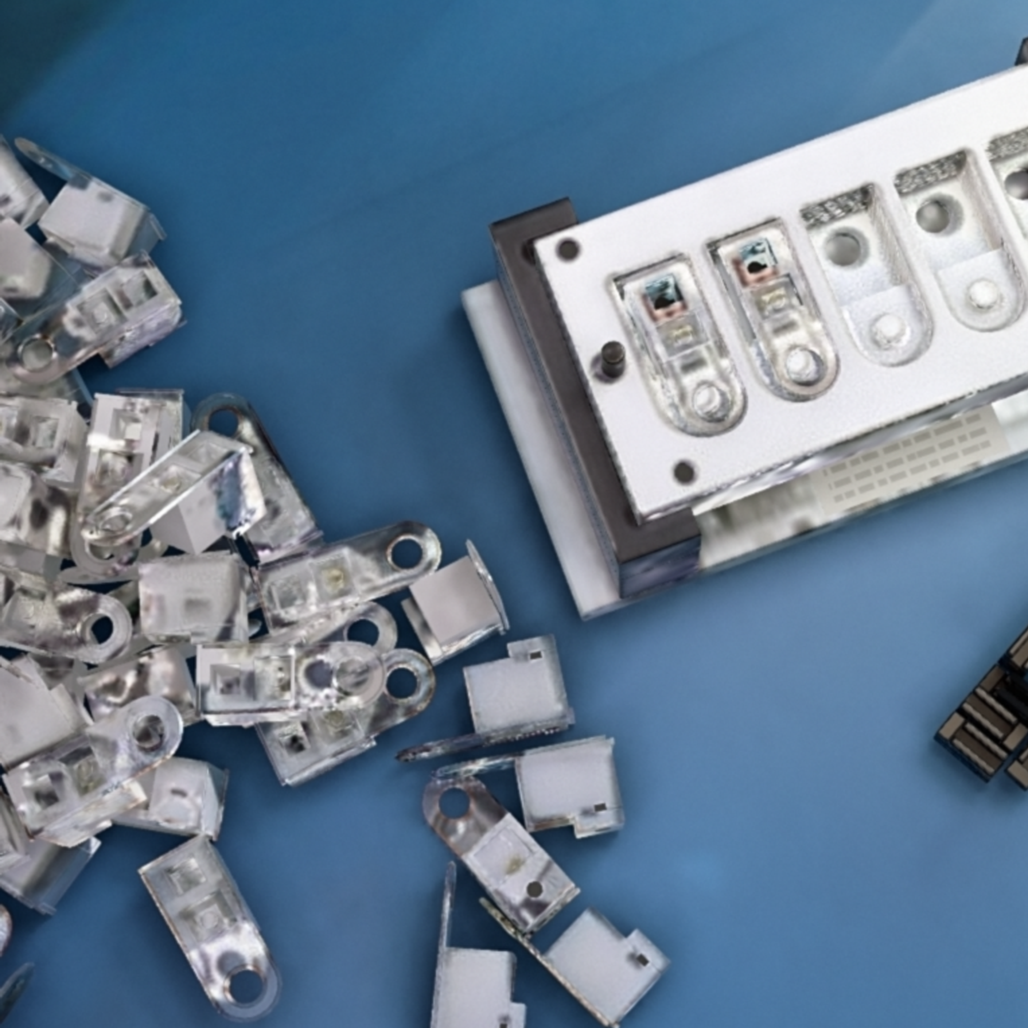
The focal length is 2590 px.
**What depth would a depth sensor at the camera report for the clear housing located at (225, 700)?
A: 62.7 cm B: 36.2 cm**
A

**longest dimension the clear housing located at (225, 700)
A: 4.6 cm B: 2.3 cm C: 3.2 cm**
A

